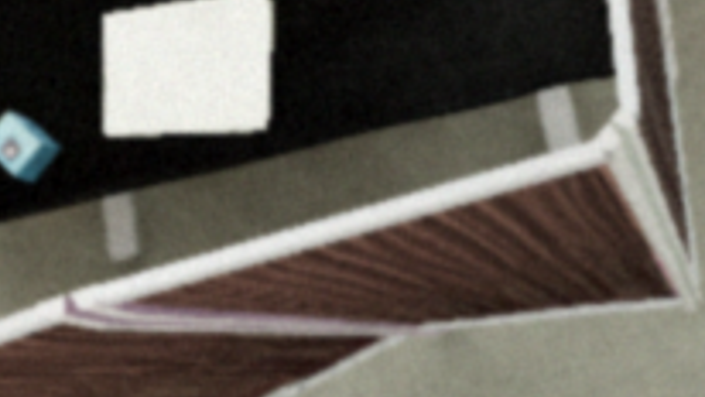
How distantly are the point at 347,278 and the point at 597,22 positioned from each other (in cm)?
91.6

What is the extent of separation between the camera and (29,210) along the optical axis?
233.6 cm

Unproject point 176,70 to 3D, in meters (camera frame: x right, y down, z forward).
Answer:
(-0.298, -0.217, 2.297)

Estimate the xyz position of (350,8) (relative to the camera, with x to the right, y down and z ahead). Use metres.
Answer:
(-0.002, -0.313, 2.243)

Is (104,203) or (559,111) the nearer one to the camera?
(559,111)

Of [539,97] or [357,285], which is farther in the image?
[539,97]

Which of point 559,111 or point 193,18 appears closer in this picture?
point 193,18

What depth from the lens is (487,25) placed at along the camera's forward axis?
7.144ft

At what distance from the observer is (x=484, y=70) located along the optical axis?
2.166 metres

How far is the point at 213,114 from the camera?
89.10 inches

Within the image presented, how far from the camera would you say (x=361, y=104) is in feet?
7.247

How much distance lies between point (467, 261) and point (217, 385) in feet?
2.578

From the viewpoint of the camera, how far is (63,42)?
2.371 metres

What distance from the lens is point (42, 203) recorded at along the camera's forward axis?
2.329m

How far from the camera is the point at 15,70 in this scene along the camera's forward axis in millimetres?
2386

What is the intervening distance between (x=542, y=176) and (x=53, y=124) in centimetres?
141.5

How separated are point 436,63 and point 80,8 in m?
0.651
